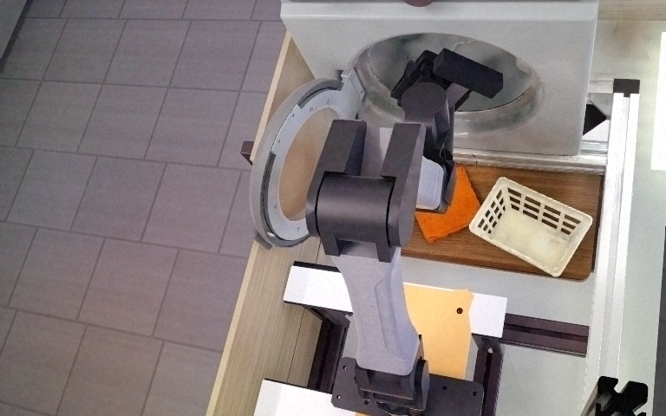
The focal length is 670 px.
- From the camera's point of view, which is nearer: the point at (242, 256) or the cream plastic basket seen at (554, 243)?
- the cream plastic basket seen at (554, 243)
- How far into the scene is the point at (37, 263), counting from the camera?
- 2.39 m
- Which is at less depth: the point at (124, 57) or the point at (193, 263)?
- the point at (193, 263)
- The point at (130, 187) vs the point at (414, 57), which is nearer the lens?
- the point at (414, 57)
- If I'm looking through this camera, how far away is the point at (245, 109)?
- 2.37 m
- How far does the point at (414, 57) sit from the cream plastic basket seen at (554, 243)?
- 0.36 m
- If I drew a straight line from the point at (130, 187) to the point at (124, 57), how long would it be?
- 0.59 m
